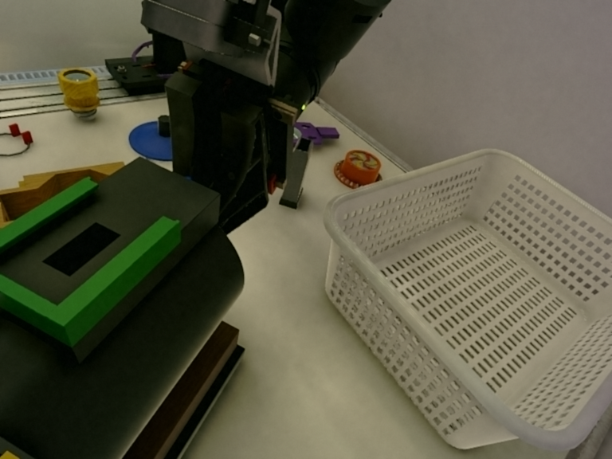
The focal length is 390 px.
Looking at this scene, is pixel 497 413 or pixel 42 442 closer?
pixel 42 442

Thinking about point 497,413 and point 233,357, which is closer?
point 497,413

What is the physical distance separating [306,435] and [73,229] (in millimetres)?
249

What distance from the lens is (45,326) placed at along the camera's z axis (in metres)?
0.148

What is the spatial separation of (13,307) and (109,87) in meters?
0.601

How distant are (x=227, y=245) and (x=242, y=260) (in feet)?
0.675

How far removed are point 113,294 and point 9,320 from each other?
0.147ft

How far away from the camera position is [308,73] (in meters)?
0.290

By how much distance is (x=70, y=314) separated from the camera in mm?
144

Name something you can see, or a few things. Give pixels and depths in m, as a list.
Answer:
- orange flanged cylinder (357, 172): 0.579 m
- clip (13, 127): 0.497 m
- yellow faceted cylinder (81, 92): 0.525 m
- white plastic basket (444, 404): 0.318 m

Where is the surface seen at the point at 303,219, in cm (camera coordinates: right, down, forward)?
(-0.4, -1.3, 51.4)

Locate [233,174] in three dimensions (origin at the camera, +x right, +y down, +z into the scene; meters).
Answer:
(-0.046, -0.035, 0.244)

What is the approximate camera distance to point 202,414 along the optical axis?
301mm

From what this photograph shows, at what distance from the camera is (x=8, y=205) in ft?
1.303

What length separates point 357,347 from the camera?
15.51 inches

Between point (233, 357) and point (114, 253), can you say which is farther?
point (233, 357)

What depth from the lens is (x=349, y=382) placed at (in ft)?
1.200

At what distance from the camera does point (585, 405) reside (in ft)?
0.895
